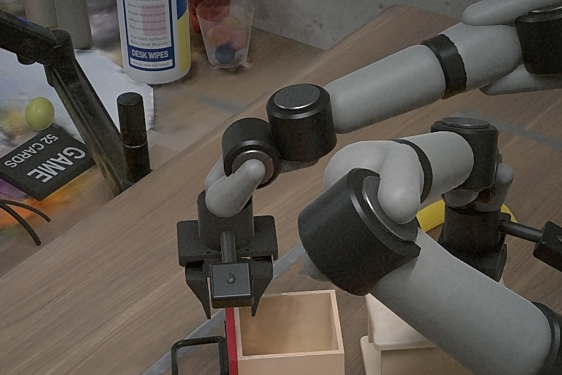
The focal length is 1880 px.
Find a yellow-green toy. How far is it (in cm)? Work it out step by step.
Pixel: (34, 112)
Endpoints: (39, 96), (39, 129)
Size in pixels = 129 - 96 = 33 px
Physical size ≈ 4.9 cm
Distance = focal length * physical size / size in pixels = 1880 * 4.9 / 33 = 279.2 cm
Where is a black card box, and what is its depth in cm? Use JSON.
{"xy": [37, 167], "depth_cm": 267.9}
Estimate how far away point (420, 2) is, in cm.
279.5
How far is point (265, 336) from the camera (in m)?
2.09
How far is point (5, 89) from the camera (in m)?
2.90
